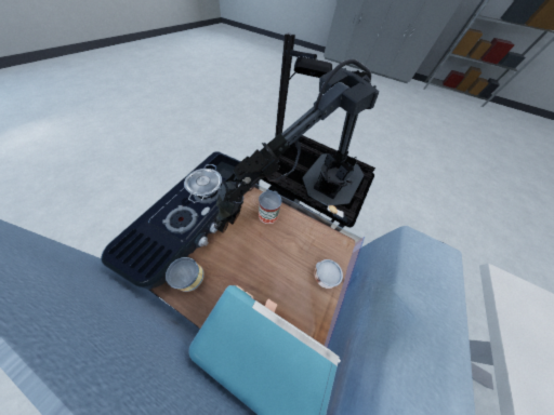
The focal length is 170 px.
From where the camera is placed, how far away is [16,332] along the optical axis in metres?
0.13

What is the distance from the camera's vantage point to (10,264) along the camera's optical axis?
0.20 meters

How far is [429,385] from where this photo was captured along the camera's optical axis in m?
0.29

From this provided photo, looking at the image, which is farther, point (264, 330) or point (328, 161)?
point (328, 161)

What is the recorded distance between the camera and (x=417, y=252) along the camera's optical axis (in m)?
0.44

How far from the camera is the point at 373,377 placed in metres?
0.33

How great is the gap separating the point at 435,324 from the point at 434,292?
66 mm

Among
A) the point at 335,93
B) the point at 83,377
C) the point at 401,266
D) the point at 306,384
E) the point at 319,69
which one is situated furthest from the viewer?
the point at 401,266

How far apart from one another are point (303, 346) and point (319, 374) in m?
0.04

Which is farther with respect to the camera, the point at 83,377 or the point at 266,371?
the point at 266,371

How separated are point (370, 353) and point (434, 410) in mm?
108

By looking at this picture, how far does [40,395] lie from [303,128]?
0.40m

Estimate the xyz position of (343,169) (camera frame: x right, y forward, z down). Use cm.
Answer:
(20.6, 52.5, -11.9)

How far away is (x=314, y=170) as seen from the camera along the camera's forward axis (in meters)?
0.70

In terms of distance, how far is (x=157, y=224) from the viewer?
17.72 inches

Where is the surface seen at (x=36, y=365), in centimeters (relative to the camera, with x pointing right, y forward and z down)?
(-16.2, 11.4, 10.7)

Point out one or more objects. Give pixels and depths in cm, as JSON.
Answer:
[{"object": "teal toy microwave", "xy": [243, 325], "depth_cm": 26.2}, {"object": "tomato sauce can", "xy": [265, 214], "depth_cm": 48.8}, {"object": "silver cookware", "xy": [194, 184], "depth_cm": 47.3}]

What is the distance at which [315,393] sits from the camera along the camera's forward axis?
0.23 meters
